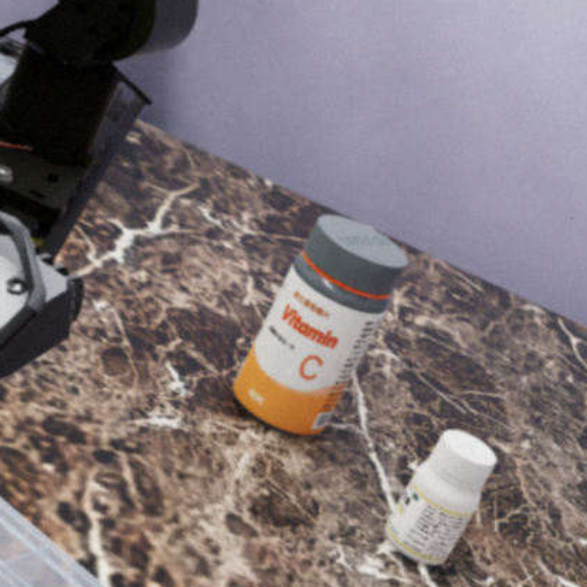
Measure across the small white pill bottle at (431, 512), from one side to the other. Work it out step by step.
Physical size ~ 3.3 cm
Edge pixels: (402, 495), (463, 530)
Size in the image = sqrt((463 - 402)**2 + (530 - 495)**2) = 70 px
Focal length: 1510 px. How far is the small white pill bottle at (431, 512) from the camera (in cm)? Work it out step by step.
Distance from the camera = focal length * physical size / size in the image = 1510 * 3.3 / 70 = 71.2 cm
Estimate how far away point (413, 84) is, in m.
1.165
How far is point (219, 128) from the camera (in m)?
1.182
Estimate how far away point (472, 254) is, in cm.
121.6
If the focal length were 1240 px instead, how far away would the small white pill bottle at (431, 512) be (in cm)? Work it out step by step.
Distance from the camera = focal length * physical size / size in the image = 1240 * 3.3 / 70 = 58.5 cm
